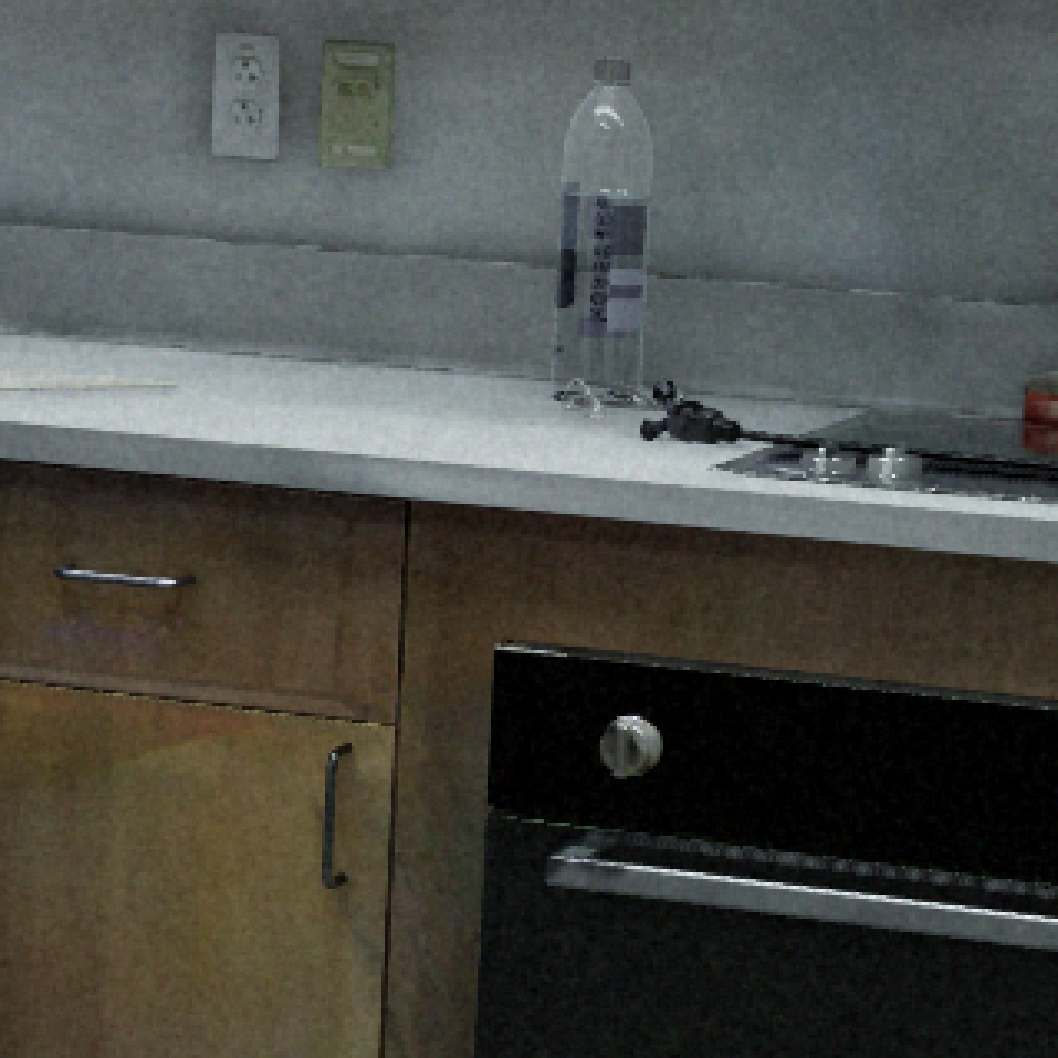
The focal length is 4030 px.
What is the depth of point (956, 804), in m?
2.899
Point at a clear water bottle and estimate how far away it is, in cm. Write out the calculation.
Position in the image: (611, 266)
Edges: (557, 239), (646, 243)
Span in pixels = √((646 - 557)² + (243 - 239)²) = 89 px
Actual span ≈ 7.6 cm
Depth = focal length × actual span / span in pixels = 4030 × 7.6 / 89 = 344.1 cm
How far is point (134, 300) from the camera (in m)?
3.753
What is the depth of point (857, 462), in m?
3.092
